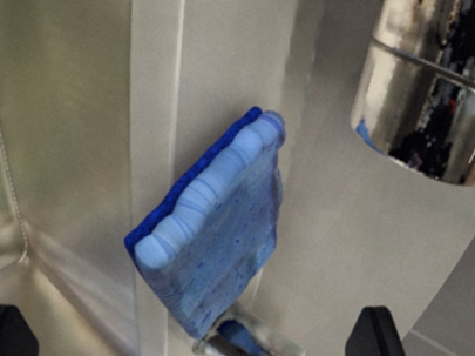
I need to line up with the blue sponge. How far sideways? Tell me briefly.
Around 1.2 centimeters right.
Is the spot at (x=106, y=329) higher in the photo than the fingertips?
No.
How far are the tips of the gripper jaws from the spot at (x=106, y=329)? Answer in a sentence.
The fingertips are 16.8 centimeters from the spot at (x=106, y=329).
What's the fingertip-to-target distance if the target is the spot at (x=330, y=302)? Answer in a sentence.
It's 14.8 centimeters.
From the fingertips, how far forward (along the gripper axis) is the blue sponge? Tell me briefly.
4.1 centimeters in the pointing direction.
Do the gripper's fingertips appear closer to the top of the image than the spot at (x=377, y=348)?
Yes.
